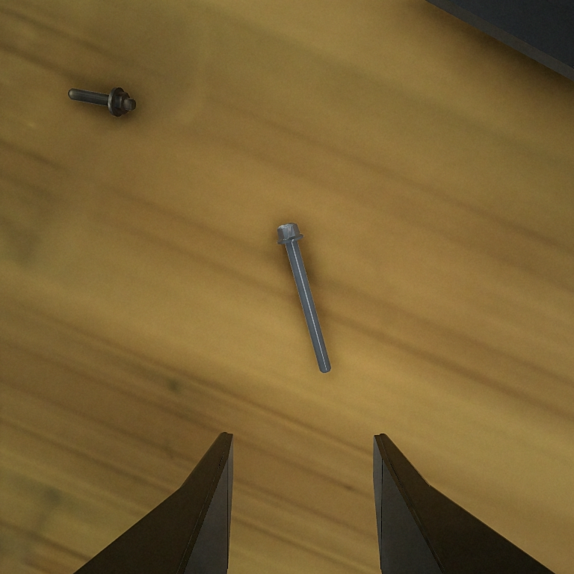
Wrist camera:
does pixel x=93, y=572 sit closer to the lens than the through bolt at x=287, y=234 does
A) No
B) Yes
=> B) Yes
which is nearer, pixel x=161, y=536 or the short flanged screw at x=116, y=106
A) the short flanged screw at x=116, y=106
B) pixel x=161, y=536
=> B) pixel x=161, y=536
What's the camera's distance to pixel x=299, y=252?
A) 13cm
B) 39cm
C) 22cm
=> C) 22cm
